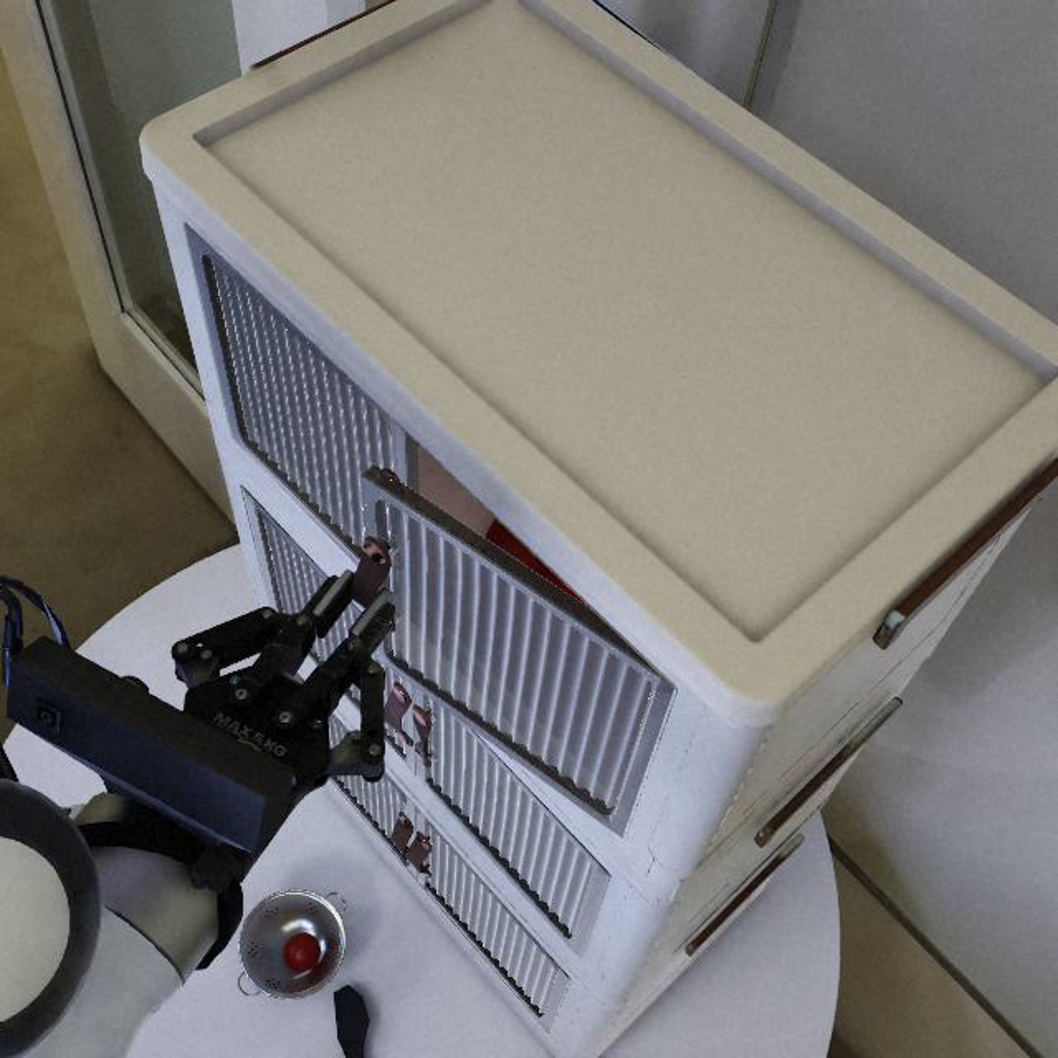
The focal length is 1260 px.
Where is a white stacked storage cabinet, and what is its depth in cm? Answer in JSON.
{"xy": [503, 934], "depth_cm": 114.2}
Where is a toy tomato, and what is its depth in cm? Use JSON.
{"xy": [293, 953], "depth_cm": 122.2}
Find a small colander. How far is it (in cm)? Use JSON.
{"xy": [301, 913], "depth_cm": 124.5}
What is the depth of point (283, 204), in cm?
69.3
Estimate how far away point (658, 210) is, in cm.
70.8
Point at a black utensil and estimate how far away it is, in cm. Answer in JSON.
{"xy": [354, 1040], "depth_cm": 120.9}
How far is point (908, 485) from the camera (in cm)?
61.3
